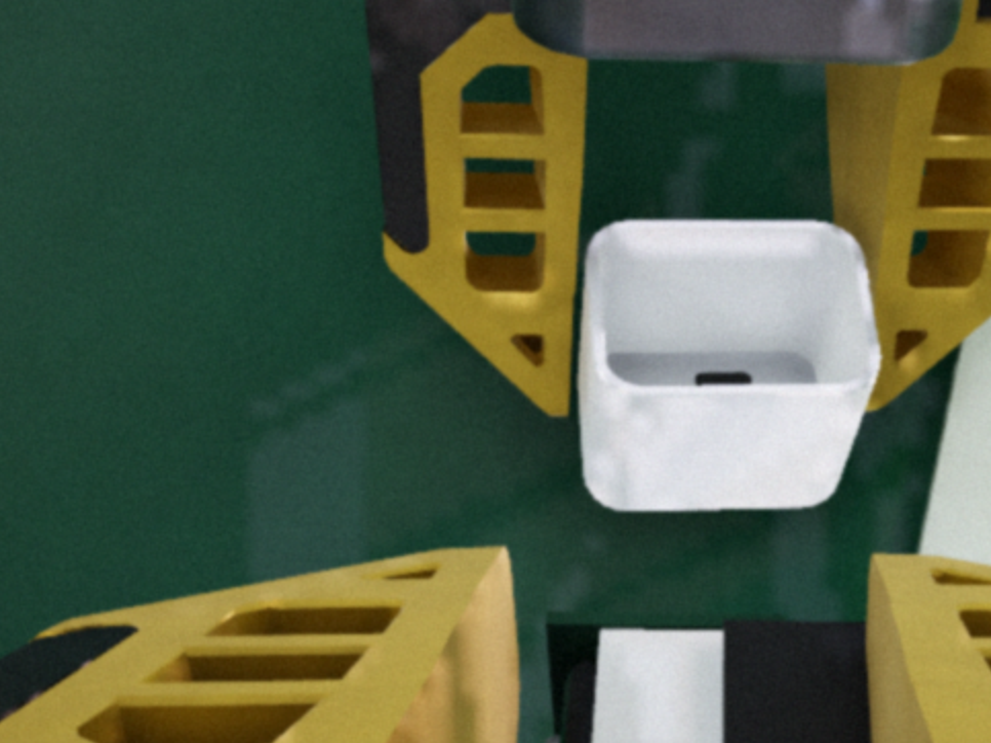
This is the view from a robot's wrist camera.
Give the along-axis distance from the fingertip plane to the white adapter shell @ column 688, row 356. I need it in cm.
12.8 cm.
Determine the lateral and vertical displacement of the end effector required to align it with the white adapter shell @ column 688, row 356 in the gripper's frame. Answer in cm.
Left 0.3 cm / down 3.4 cm.
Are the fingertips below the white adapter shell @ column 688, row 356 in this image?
Yes.
